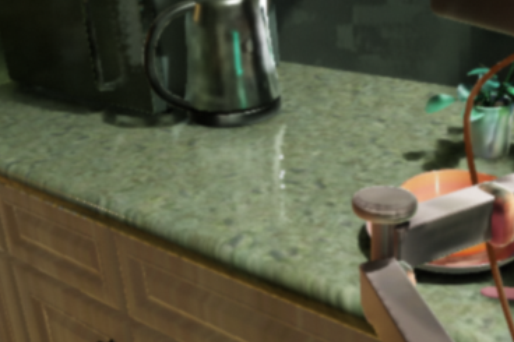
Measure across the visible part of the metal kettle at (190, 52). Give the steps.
Real size ≈ 21.2 cm
Edges: (142, 58), (270, 44)
Size in pixels = √((270 − 142)² + (58 − 44)²) = 129 px
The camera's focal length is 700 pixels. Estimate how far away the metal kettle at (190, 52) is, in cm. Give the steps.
Depth = focal length × real size ÷ size in pixels = 700 × 21.2 ÷ 129 = 115.0 cm
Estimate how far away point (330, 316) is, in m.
0.713
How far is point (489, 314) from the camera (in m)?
0.654
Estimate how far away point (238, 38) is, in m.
1.135
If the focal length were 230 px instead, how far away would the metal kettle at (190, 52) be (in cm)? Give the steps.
Depth = focal length × real size ÷ size in pixels = 230 × 21.2 ÷ 129 = 37.8 cm
